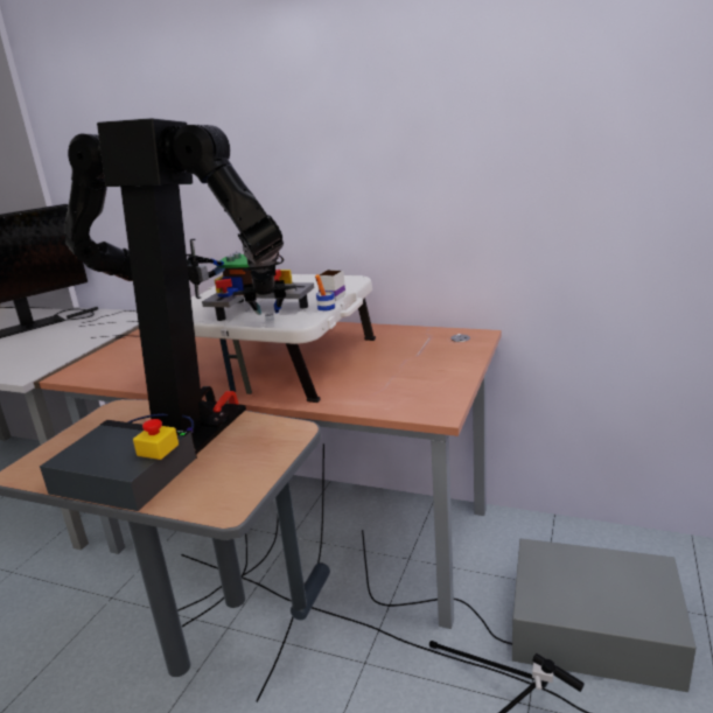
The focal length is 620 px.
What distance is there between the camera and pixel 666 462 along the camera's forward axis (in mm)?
2092

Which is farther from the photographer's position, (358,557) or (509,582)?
(358,557)

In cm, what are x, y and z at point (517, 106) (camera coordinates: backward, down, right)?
(-183.0, -74.1, 47.8)

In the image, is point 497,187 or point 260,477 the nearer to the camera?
point 260,477

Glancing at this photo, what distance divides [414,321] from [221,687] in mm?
1299

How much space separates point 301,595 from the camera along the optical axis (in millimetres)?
1663

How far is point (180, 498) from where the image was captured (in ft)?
4.305

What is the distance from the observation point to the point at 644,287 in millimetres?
1900

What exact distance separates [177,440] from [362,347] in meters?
0.851

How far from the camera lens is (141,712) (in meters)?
1.703

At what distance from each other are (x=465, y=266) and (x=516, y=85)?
0.570 m

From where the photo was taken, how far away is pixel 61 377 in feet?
6.719

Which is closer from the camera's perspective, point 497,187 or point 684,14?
point 684,14

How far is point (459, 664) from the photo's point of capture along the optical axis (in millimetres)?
1757

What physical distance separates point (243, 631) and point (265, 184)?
149.9cm

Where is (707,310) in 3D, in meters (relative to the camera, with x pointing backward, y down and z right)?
(-1.862, -0.138, 1.061)

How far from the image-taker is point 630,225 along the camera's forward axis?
1.846 metres

